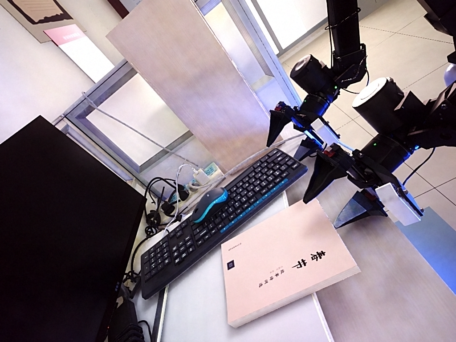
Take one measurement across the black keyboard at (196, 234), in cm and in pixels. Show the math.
True size ≈ 44.1 cm
Edges: (141, 280), (292, 157)
Size in pixels = √((292 - 141)² + (280 - 157)²) = 195 px
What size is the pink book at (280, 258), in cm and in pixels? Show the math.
True size ≈ 21.0 cm
Edges: (224, 283), (337, 233)
Size in pixels = √((337 - 224)² + (283 - 233)²) = 124 px
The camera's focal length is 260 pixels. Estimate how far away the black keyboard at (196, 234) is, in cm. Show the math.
Depth = focal length · true size / size in pixels = 260 · 44.1 / 195 = 58.8 cm
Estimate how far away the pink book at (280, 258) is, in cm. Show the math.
Depth = focal length · true size / size in pixels = 260 · 21.0 / 124 = 44.0 cm
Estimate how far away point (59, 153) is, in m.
0.582
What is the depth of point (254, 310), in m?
0.394
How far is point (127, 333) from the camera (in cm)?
49.6
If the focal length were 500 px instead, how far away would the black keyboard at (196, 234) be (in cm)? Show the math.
Depth = focal length · true size / size in pixels = 500 · 44.1 / 195 = 113.1 cm
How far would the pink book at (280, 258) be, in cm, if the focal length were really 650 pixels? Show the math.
Depth = focal length · true size / size in pixels = 650 · 21.0 / 124 = 110.1 cm
